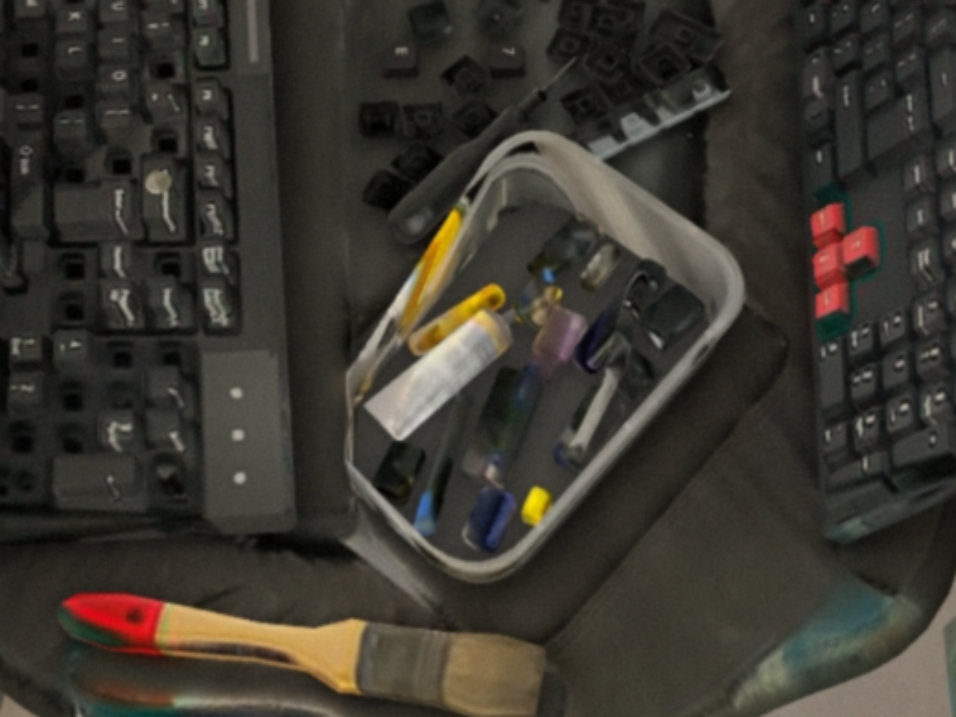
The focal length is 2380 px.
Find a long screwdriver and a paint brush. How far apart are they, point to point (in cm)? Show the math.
Long screwdriver: at (419, 203), depth ~ 99.2 cm
Paint brush: at (363, 668), depth ~ 89.8 cm
Offset in the image plane ~ 18.2 cm
Depth offset = 99.2 - 89.8 = 9.4 cm
Distance = sqrt(offset in the image plane**2 + depth offset**2) = sqrt(18.2**2 + 9.4**2) = 20.5 cm
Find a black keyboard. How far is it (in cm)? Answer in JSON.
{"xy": [137, 323], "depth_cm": 97.2}
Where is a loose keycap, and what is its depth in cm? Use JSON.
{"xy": [430, 128], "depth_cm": 102.6}
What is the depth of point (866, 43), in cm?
98.2
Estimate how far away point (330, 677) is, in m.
0.899
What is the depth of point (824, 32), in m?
1.011
